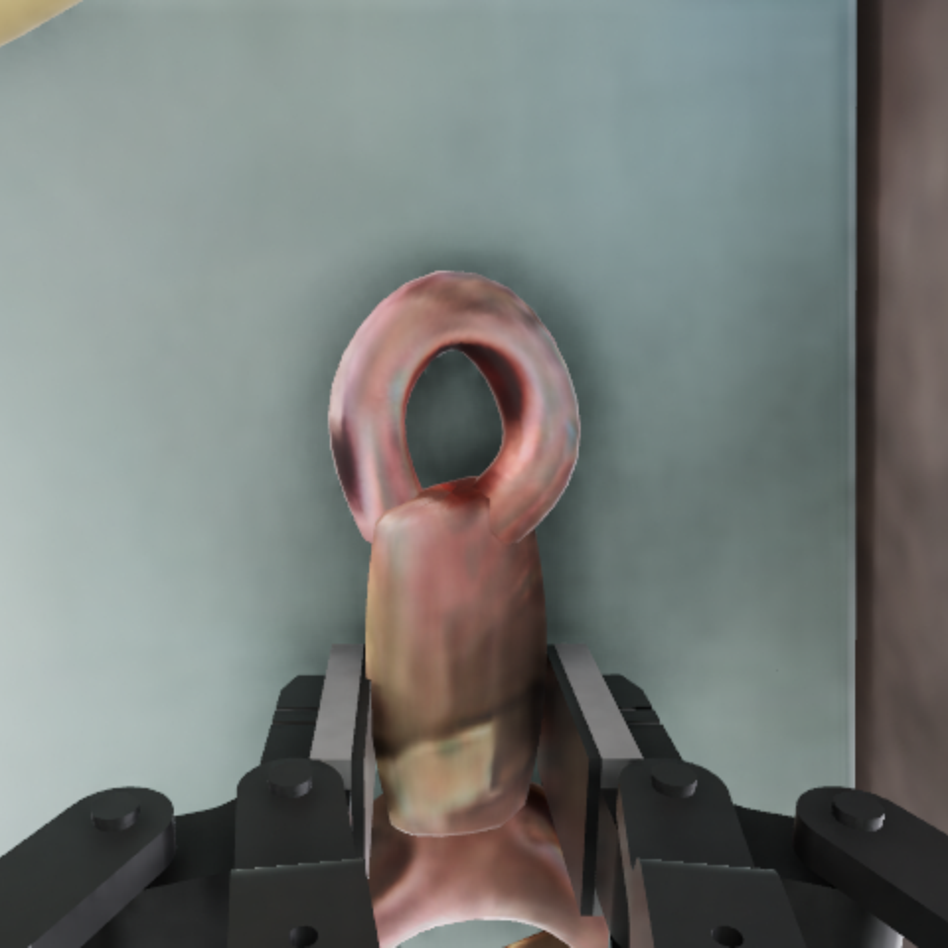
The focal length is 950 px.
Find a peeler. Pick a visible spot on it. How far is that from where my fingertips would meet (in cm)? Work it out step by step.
Where the fingertips would meet: at (459, 719), depth ≈ 14.6 cm
Peeler: at (484, 591), depth ≈ 13.2 cm
Forward = object depth − fingertip depth = 13.2 − 14.6 = -1.4 cm
Right of the fingertips ≈ 0.3 cm
Down from the fingertips ≈ -2.1 cm
Distance = √(forward² + right² + down²) = √((-1.4)² + 0.3² + (-2.1)²) = 2.5 cm
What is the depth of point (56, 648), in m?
0.160
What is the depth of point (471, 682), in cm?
13.5
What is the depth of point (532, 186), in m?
0.133
